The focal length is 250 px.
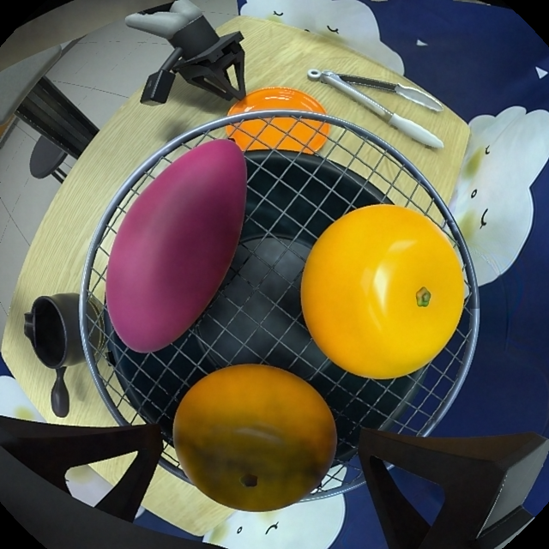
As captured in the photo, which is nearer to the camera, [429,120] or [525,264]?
[525,264]

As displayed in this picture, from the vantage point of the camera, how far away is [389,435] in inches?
2.63

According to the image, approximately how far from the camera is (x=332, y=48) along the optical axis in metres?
0.344

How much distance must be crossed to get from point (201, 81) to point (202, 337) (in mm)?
339

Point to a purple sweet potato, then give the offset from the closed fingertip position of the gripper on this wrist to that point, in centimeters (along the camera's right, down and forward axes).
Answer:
(154, 244), offset (-3.7, -8.5, -0.5)

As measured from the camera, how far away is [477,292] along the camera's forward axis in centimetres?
12.2

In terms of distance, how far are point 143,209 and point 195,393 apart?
7.7cm

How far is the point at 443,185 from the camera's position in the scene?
31.9 centimetres

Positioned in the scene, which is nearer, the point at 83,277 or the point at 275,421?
the point at 275,421

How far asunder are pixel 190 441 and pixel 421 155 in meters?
0.453

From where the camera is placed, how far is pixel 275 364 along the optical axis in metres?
0.228

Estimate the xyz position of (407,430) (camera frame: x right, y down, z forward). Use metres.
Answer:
(0.132, 0.154, 0.184)

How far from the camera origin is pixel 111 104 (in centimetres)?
113.9

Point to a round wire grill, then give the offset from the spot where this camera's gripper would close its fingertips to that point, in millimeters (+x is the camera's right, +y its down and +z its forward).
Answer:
(91,252), offset (-113, -89, 41)

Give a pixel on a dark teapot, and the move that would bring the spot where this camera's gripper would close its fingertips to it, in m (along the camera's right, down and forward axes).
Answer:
(46, 332), offset (-0.340, 0.014, 0.165)

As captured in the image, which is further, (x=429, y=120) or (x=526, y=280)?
(x=429, y=120)

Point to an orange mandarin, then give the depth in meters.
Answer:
[280, 436], 0.073 meters

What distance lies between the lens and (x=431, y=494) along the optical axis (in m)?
0.102

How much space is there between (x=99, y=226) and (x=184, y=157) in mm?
90

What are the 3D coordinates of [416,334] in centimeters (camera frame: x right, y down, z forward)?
(4.7, 2.0, 7.1)

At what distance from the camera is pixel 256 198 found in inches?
7.40
